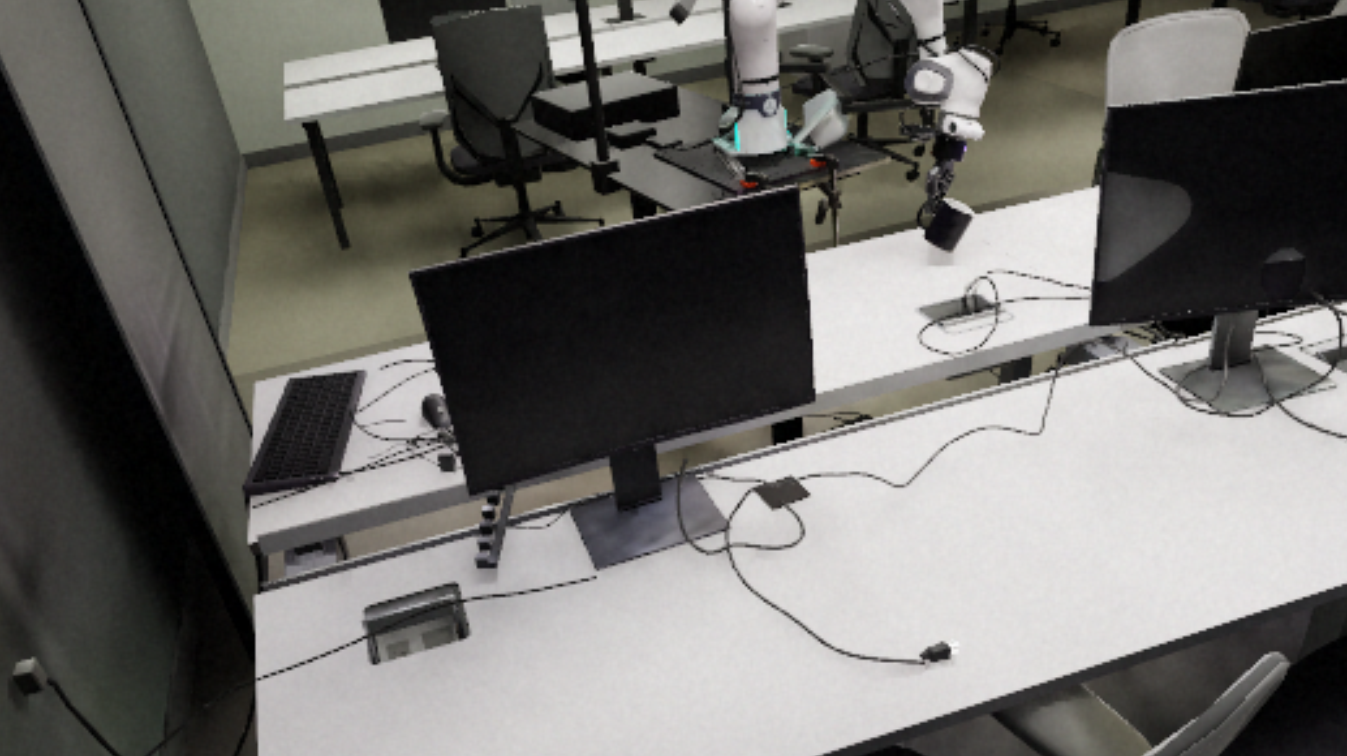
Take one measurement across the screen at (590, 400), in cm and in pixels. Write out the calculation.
Actual span: about 56.8 cm
Opposite edges: (453, 431), (812, 351)
Span in pixels = sqrt((812 - 453)^2 + (431 - 351)^2) = 368 px
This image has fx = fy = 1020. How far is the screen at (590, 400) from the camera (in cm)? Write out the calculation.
Depth = focal length * actual span / span in pixels = 1020 * 56.8 / 368 = 157.4 cm
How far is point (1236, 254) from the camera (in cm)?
166.1
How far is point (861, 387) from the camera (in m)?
1.989
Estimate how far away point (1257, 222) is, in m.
1.636
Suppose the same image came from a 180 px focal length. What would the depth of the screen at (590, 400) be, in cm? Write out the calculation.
Depth = focal length * actual span / span in pixels = 180 * 56.8 / 368 = 27.8 cm
